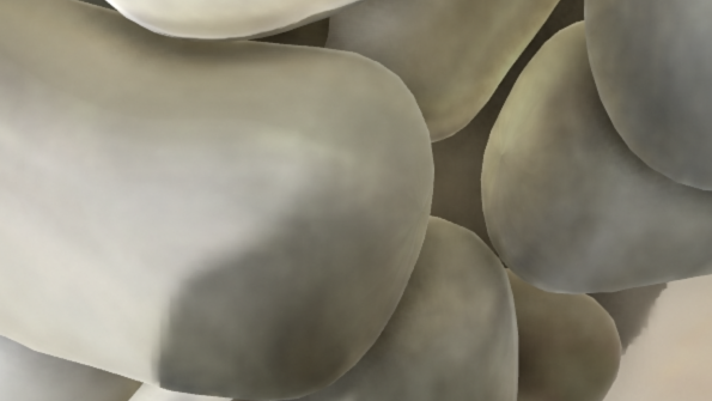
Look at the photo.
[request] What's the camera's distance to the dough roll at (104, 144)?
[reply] 3.4 inches
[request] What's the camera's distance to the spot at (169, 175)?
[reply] 3.4 inches
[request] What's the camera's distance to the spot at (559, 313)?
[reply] 5.7 inches
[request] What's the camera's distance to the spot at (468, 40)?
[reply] 4.4 inches
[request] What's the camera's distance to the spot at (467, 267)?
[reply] 4.6 inches
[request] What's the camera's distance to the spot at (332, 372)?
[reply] 3.8 inches
